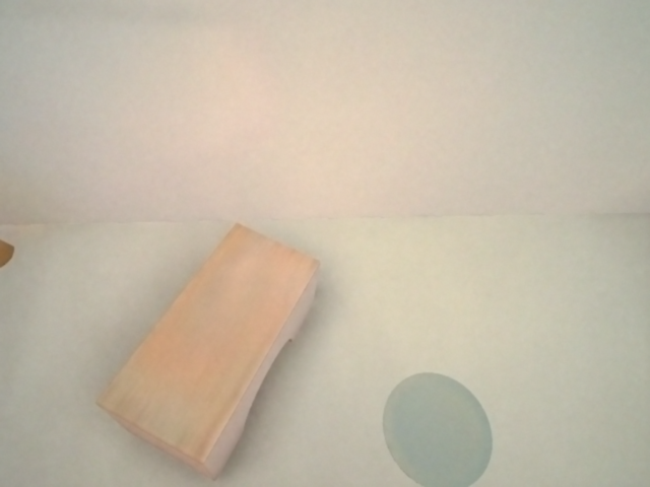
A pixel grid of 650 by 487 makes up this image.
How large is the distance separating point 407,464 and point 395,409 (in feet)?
0.05

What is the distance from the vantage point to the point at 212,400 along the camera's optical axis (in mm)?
99

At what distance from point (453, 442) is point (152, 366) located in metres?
0.09

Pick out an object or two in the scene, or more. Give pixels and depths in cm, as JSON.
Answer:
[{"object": "wooden bridge block", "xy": [250, 307], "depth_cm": 11.3}]

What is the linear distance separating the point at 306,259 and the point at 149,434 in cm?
5.9

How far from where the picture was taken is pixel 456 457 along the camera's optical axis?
12.6cm

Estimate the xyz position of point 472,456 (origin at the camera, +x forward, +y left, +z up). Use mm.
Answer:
(126, -44, -63)

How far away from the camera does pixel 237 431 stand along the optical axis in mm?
113

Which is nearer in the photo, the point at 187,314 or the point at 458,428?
the point at 187,314

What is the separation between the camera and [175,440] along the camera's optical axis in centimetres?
9.3

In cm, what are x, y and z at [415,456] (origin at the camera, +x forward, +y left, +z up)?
(12.4, -2.7, -6.3)

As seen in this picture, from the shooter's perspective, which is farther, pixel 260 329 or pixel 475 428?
pixel 475 428

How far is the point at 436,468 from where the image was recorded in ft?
0.40

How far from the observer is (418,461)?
0.12 metres

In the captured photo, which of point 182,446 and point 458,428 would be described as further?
point 458,428

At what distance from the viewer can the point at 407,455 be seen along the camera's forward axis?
12.4 cm

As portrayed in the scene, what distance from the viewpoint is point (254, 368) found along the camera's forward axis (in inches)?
4.10

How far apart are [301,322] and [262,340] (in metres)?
0.03
